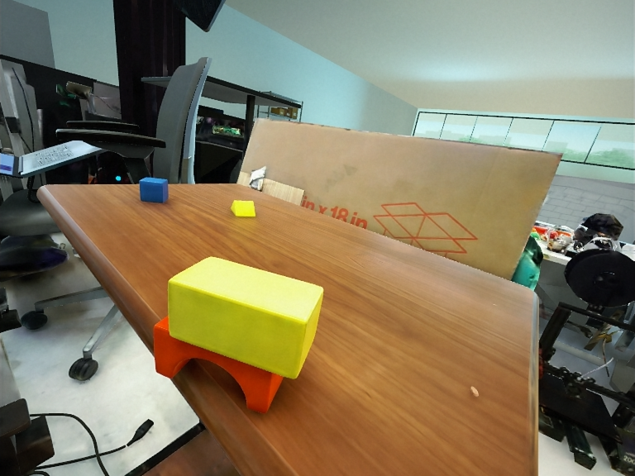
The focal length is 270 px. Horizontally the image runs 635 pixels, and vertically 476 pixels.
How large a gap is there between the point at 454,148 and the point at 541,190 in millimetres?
124

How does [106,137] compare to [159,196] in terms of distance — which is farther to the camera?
[106,137]

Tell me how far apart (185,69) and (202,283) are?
1297 mm

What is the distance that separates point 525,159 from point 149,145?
34.98 inches

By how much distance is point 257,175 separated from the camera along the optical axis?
0.64 metres

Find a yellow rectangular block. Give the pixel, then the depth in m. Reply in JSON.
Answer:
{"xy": [266, 327], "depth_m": 0.102}

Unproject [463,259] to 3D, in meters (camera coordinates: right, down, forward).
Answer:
(0.207, 0.031, 0.381)

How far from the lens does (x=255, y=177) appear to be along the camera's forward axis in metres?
0.64

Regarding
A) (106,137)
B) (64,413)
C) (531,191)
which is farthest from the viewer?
(64,413)

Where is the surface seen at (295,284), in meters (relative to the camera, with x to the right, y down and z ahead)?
(-0.010, 0.021, 0.121)

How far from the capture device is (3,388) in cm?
30.9

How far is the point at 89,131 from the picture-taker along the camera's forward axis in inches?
27.44

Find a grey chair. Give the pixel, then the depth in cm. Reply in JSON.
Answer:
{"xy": [184, 106], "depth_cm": 88.5}

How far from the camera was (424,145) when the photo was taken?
0.42 metres

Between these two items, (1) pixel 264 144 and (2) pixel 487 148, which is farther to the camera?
(1) pixel 264 144

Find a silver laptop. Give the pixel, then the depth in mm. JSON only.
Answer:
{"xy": [22, 164], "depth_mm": 868}

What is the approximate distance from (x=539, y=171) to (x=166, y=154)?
1312 mm

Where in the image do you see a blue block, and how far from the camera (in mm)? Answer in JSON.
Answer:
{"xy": [152, 192], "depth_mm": 391}

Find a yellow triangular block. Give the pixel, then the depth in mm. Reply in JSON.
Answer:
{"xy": [241, 206], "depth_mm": 406}

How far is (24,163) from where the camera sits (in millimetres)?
878

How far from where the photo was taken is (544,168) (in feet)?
1.10

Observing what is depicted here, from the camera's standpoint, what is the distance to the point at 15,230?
752 mm
